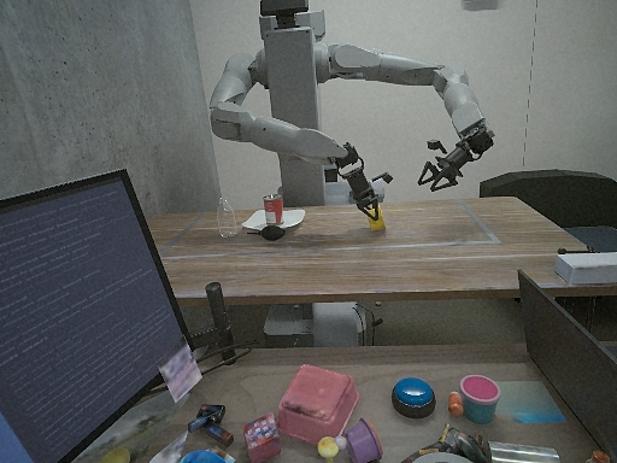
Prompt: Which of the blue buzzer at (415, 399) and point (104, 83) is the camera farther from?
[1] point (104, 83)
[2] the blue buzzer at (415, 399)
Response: 1

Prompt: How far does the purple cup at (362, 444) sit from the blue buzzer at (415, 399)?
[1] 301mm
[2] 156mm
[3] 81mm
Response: 2

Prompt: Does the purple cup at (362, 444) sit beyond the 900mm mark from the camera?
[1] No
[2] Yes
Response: 1

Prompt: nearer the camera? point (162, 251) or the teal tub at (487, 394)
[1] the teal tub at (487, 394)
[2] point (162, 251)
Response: 1

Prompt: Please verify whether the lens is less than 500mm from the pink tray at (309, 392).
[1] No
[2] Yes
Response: 1

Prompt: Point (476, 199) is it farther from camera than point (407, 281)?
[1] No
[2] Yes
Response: 2

